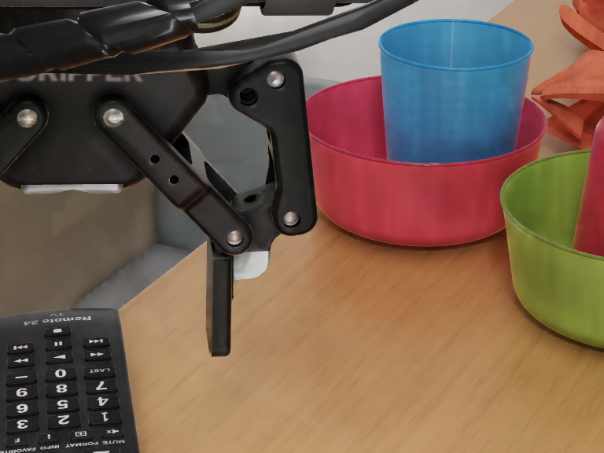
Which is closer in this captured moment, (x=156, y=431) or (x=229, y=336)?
(x=229, y=336)

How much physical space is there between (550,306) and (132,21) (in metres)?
0.346

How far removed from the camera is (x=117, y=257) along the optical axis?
4.000 feet

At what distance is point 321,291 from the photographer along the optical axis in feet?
2.248

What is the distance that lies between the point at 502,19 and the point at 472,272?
1.229 feet

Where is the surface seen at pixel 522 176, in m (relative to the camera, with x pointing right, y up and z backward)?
(0.097, 0.022, -0.688)

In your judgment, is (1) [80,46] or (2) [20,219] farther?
(2) [20,219]

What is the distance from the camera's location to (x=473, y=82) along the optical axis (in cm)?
70.4

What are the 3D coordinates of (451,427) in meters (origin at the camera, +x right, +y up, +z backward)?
(0.056, -0.075, -0.586)

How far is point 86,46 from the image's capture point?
331 mm

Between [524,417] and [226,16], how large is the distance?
257 mm

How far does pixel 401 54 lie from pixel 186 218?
510 millimetres

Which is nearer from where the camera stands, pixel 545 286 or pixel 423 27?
pixel 545 286

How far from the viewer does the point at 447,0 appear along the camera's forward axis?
122.2cm

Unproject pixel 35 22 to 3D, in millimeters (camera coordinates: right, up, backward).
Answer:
(-74, 57, -436)

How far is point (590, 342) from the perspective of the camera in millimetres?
634

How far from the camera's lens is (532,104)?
758mm

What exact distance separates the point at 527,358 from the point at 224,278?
0.177 m

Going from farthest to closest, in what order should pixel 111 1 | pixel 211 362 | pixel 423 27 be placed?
pixel 423 27 → pixel 211 362 → pixel 111 1

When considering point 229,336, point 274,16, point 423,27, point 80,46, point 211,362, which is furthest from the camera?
point 274,16

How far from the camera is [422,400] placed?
0.603 metres

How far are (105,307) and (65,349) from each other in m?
0.587

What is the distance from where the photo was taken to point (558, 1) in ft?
3.525
